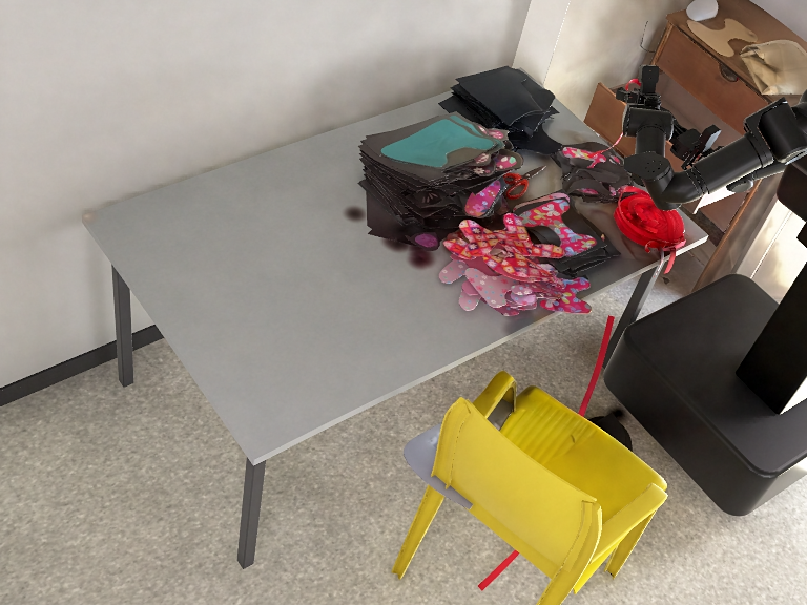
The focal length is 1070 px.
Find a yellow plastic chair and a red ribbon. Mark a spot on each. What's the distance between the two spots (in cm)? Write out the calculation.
Yellow plastic chair: pixel (570, 526), depth ≈ 234.0 cm
Red ribbon: pixel (629, 213), depth ≈ 302.8 cm
Gap in the image plane ≈ 79.0 cm
Depth gap = 302.8 - 234.0 = 68.8 cm
Total distance = √(gap in the image plane² + depth gap²) = √(79.0² + 68.8²) = 104.8 cm
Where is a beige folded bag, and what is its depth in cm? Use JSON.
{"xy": [777, 65], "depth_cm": 330.5}
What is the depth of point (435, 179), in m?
2.77
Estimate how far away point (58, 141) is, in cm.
254.2
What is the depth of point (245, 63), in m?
2.74
